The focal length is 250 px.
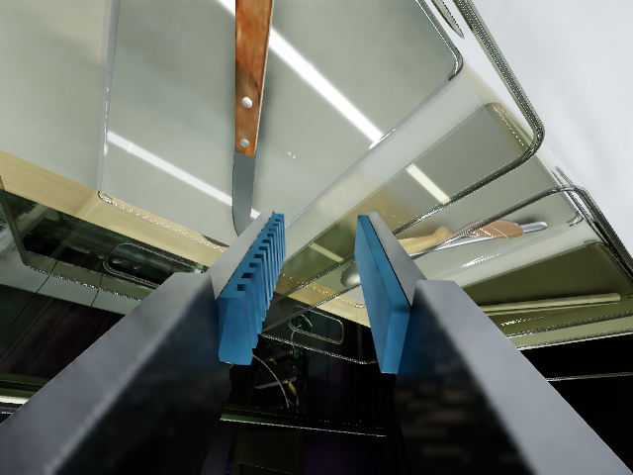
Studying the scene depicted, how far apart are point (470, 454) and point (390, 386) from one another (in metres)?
1.365

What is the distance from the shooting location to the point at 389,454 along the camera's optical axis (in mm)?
1025

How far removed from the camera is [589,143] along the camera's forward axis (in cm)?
15.4

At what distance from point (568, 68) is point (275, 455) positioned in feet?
4.636

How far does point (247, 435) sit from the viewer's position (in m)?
1.291

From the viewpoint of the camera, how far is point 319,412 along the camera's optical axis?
1.078 meters

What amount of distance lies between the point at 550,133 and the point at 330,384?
1.290 m

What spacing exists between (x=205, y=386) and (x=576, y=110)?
0.216 m

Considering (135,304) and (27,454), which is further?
(135,304)

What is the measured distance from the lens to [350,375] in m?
1.282

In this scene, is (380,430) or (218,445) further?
(218,445)

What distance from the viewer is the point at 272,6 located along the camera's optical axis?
108 mm

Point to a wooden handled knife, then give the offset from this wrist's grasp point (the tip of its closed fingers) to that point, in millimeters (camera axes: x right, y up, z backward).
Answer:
[249,77], offset (-36, 81, -39)

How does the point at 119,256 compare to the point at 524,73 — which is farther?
the point at 119,256

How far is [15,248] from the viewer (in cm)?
98.3

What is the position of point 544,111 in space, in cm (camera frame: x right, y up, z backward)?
(13.2, 7.3, -14.2)

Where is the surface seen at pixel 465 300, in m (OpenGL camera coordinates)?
(0.020, -0.008, -0.033)

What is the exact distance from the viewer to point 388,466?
1.009 meters
